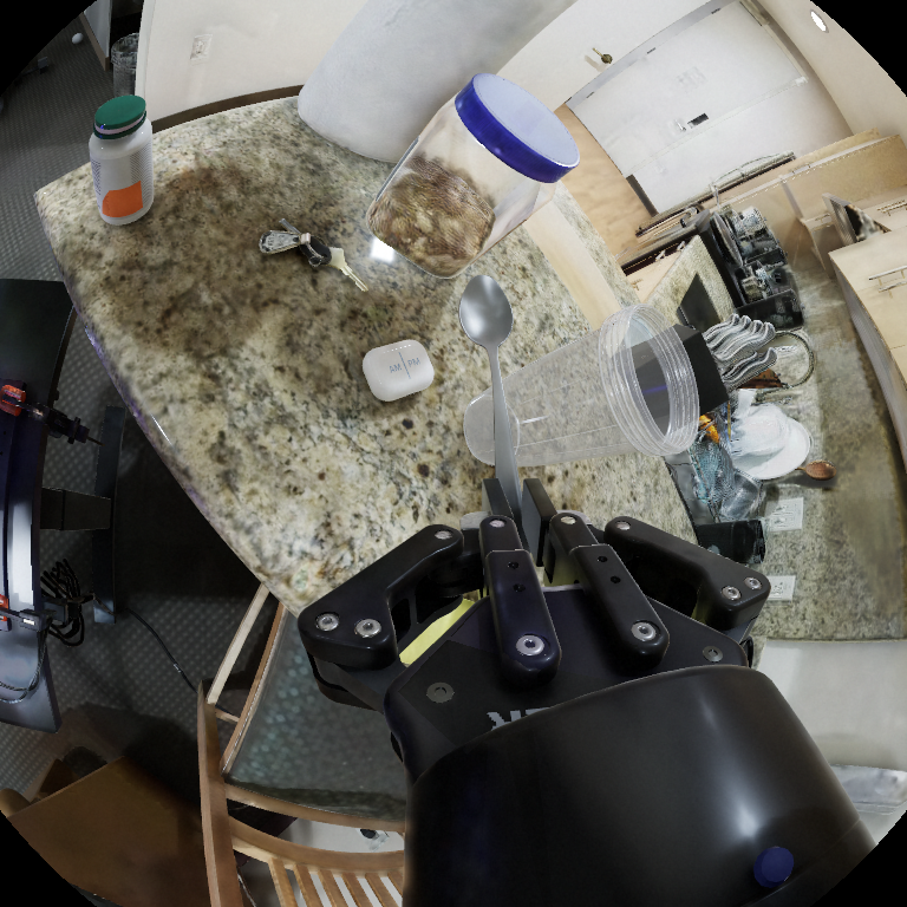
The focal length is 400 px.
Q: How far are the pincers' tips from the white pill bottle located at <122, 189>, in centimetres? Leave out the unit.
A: 34.5
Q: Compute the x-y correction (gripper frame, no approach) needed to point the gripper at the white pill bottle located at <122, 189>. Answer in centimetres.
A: left 26.8, up 20.2
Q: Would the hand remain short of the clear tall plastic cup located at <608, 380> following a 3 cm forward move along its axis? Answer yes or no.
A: Yes
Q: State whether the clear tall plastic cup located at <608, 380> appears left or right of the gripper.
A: right
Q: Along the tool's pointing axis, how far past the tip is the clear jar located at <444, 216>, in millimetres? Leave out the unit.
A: 189
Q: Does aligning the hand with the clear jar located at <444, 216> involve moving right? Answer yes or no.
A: No
